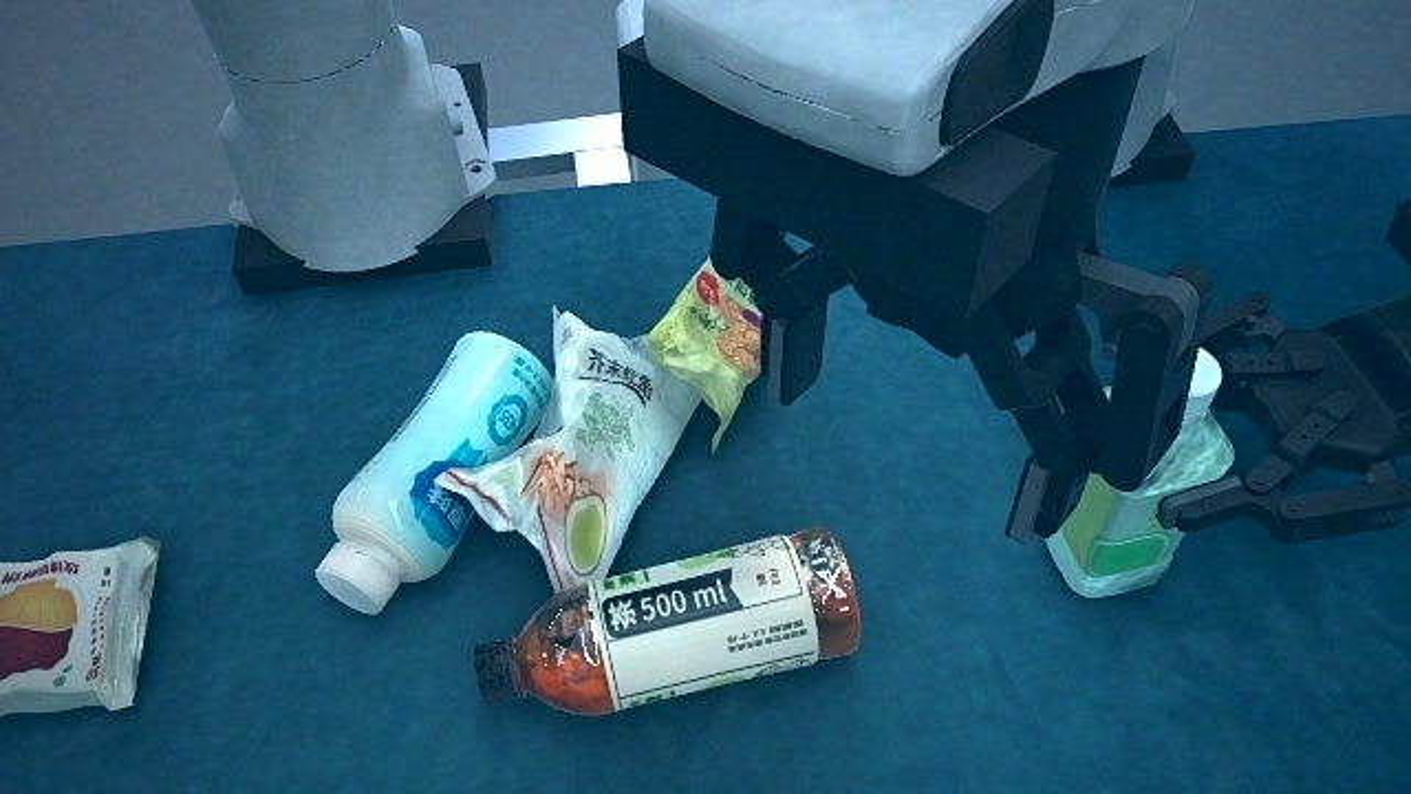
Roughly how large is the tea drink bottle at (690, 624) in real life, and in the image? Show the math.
Real size ≈ 17.2 cm
Endpoints: (511, 668), (852, 586)
Size in pixels = √((852 - 511)² + (668 - 586)²) = 351 px
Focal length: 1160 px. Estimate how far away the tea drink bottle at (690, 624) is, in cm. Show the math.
Depth = focal length × real size / size in pixels = 1160 × 17.2 / 351 = 56.8 cm
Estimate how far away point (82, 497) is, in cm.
69.6
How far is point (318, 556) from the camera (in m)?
0.663
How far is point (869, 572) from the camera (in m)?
0.643
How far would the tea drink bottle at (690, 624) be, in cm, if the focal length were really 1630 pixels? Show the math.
Depth = focal length × real size / size in pixels = 1630 × 17.2 / 351 = 79.9 cm
